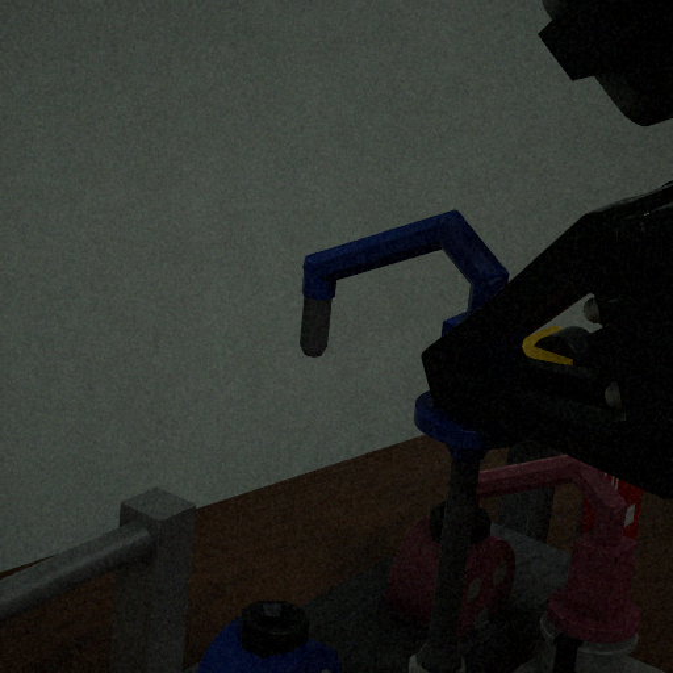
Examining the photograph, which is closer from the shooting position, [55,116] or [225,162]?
[55,116]

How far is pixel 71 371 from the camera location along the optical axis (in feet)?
2.627

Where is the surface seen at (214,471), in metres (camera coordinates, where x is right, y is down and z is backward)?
(-0.061, 0.068, -0.892)

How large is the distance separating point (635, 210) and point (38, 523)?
0.476m

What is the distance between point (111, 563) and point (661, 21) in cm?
18.5

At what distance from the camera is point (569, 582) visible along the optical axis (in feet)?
1.929

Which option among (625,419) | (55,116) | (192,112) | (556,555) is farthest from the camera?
(192,112)

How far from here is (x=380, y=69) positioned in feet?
2.901

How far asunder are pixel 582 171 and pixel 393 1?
0.695ft

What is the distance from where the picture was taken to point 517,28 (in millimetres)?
952

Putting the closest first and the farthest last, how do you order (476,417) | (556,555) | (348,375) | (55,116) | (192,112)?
(476,417)
(556,555)
(55,116)
(192,112)
(348,375)

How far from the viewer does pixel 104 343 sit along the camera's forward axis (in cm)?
81.0

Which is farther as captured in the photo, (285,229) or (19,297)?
(285,229)

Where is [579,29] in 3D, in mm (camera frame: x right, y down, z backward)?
(54, -68, -391)

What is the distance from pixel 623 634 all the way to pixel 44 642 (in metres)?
0.279

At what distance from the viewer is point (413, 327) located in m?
0.970

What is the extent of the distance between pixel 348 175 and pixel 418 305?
106 mm

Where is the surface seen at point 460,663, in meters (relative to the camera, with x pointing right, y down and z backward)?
(0.035, 0.093, -0.504)

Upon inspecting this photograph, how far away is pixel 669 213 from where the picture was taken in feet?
1.222

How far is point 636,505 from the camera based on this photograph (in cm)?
72.0

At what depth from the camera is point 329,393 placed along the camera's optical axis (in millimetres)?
937

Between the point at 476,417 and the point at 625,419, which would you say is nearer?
the point at 625,419

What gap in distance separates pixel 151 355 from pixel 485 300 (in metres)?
0.396
